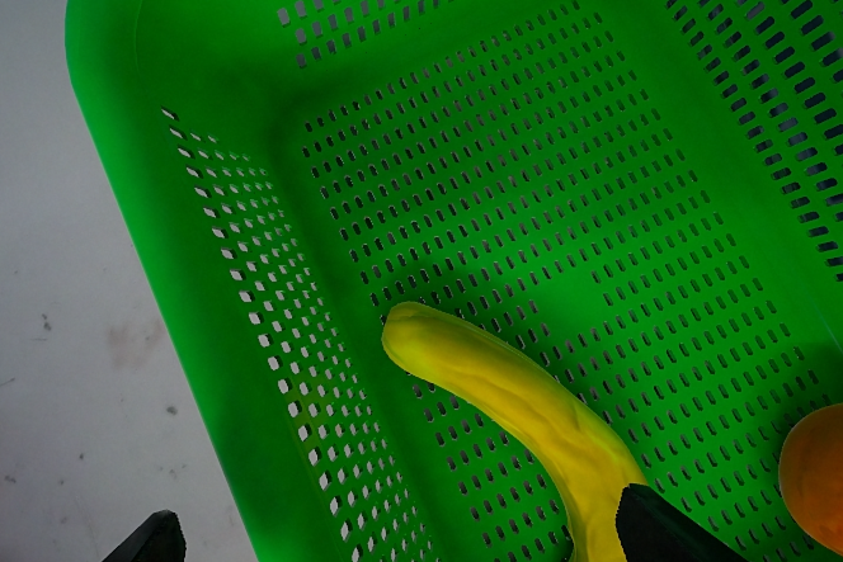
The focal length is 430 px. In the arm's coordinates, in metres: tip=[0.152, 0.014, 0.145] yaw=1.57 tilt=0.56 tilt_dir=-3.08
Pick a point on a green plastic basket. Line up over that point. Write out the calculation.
Green plastic basket: pixel (128, 34)
Spot straight below the gripper: (401, 414)
Error right in the image ~ -0.076 m
Error up in the image ~ 0.132 m
Image right, in the arm's axes = (cos(yaw), sin(yaw)) = (cos(1.57), sin(1.57)) = (0.001, 1.000)
Image up, in the arm's axes = (-sin(yaw), cos(yaw)) = (-1.000, 0.001)
Move = error right * image right + error up * image up = -0.076 * (0.001, 1.000) + 0.132 * (-1.000, 0.001) = (-0.132, -0.076) m
Target = tip + move = (0.152, 0.014) + (-0.132, -0.076) = (0.020, -0.062) m
Length of the move = sqrt((-0.132)**2 + (-0.076)**2) = 0.152 m
Lined up already (within 0.02 m)? 0.152 >= 0.02, so no
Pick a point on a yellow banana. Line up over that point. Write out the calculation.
Yellow banana: pixel (587, 489)
Spot straight below the gripper: (401, 414)
Error right in the image ~ 0.067 m
Error up in the image ~ -0.022 m
Image right, in the arm's axes = (cos(yaw), sin(yaw)) = (cos(1.57), sin(1.57)) = (0.001, 1.000)
Image up, in the arm's axes = (-sin(yaw), cos(yaw)) = (-1.000, 0.001)
Move = error right * image right + error up * image up = 0.067 * (0.001, 1.000) + (-0.022) * (-1.000, 0.001) = (0.022, 0.067) m
Target = tip + move = (0.152, 0.014) + (0.022, 0.067) = (0.174, 0.081) m
Length of the move = sqrt(0.022**2 + 0.067**2) = 0.071 m
Lined up already (within 0.02 m)? 0.071 >= 0.02, so no
